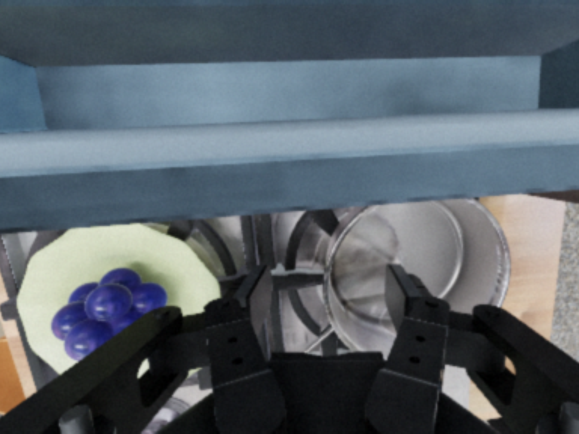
Move the jaws to point at point 2,287: how far each way, in cm? Roughly is fine. Spell it out.
=> left by twenty centimetres, down by two centimetres
how much to nudge the hand left or right for point 9,386
Report lengths in cm. Roughly is fine. Spell it out.
=> left by twenty-eight centimetres
In the left-right direction, how far is point 20,243 from the fingers, in cm? Roughly is fine. Spell it out.
=> left by seventeen centimetres
Estimate the distance between the camera and point 20,243. Report lengths in cm. Roughly is fine. Spell it out.
=> seventeen centimetres
Robot self-check: advance 2 centimetres in gripper direction; still short of point 2,287?
=> yes
How much up or down, in end-effector terms, separates the jaws' aim from point 9,386, in cm? Roughly is fine. Spell it out.
=> down by fourteen centimetres
how much further does the gripper need to advance to be level with point 9,386
Report lengths in cm. Roughly is fine. Spell it out.
=> nine centimetres
